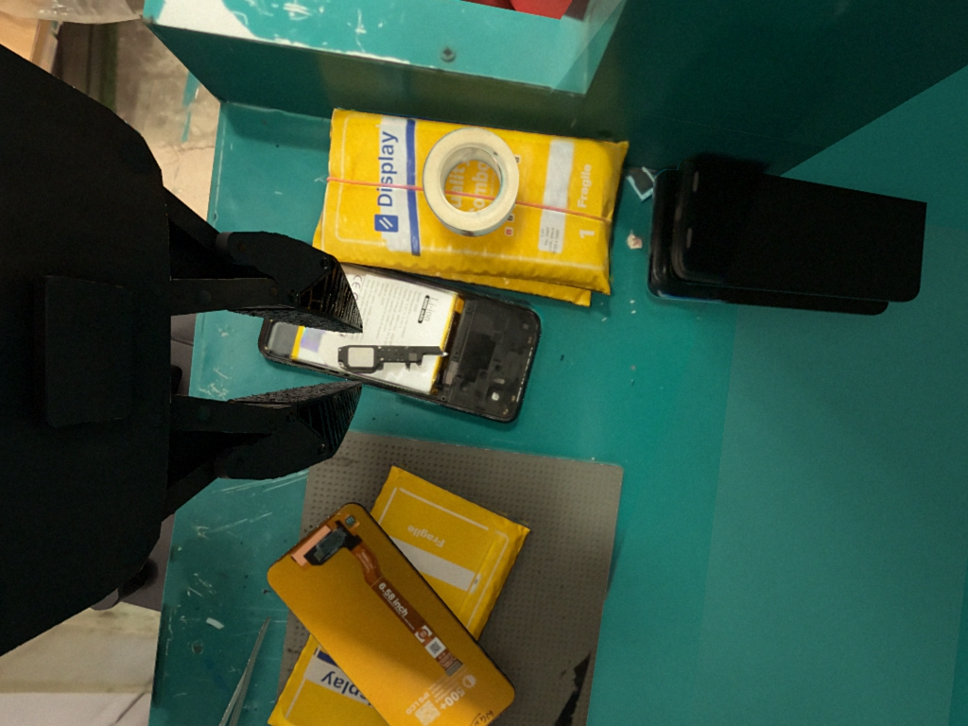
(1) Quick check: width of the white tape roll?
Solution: That'd be about 4.9 cm.
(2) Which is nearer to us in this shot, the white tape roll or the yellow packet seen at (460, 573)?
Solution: It looks like the white tape roll is nearer.
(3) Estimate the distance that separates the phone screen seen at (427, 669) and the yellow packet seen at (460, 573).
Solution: roughly 5.9 cm
